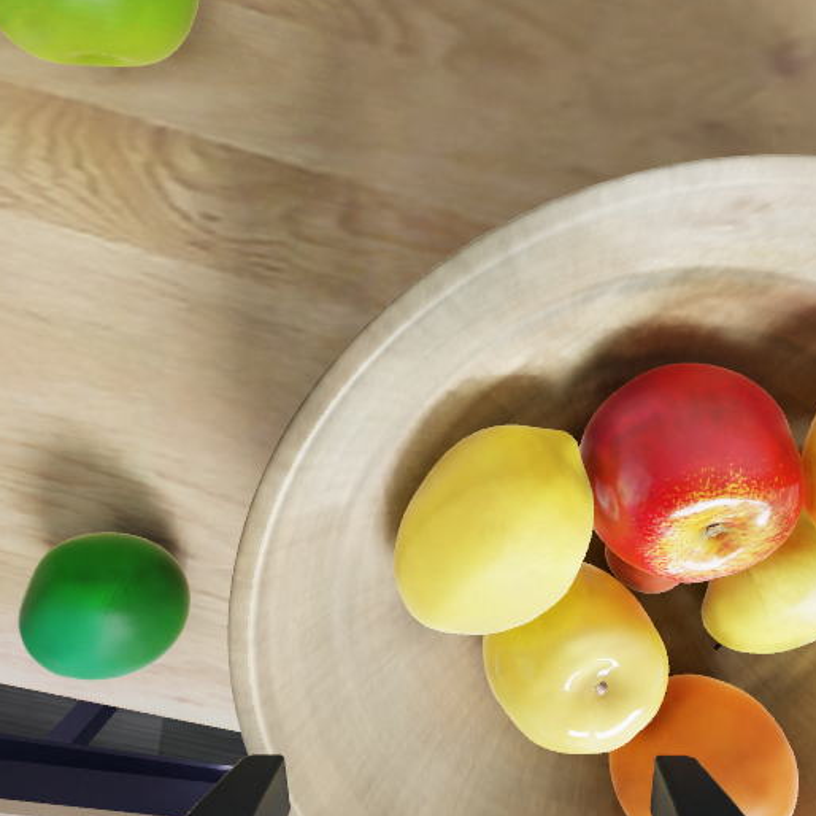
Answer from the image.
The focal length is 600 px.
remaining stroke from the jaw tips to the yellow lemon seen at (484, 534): 7.6cm.
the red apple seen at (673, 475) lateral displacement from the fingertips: 6.4cm to the right.
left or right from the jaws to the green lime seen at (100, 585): Left.
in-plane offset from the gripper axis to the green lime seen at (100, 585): 15.7cm to the left and 1.4cm down.
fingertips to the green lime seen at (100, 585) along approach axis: 12.1cm.
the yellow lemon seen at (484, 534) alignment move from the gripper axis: 0.2cm to the right and 2.9cm up.
